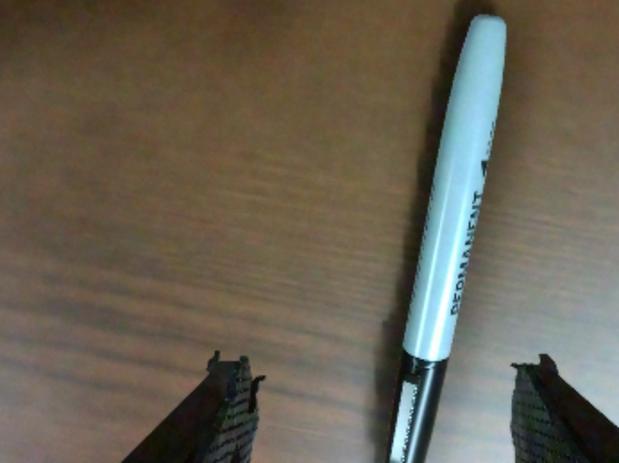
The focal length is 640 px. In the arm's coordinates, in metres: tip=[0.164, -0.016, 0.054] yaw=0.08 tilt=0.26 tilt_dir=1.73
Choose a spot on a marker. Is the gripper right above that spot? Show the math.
Marker: at (474, 86)
Where the gripper would land: (387, 240)
Offset right in the picture ≈ 0.019 m
Offset up in the picture ≈ 0.042 m
Picture right, in the arm's axes = (cos(yaw), sin(yaw)) = (cos(0.08), sin(0.08)) = (0.997, 0.080)
Picture up, in the arm's axes = (-sin(yaw), cos(yaw)) = (-0.080, 0.997)
Move = offset right × picture right + offset up × picture up = 0.019 × (0.997, 0.080) + 0.042 × (-0.080, 0.997) = (0.016, 0.043) m
Target = tip + move = (0.164, -0.016) + (0.016, 0.043) = (0.180, 0.027) m
Distance to move = √(0.016² + 0.043²) = 0.046 m
Lined up (within 0.02 m)? 0.046 ≥ 0.02, so no
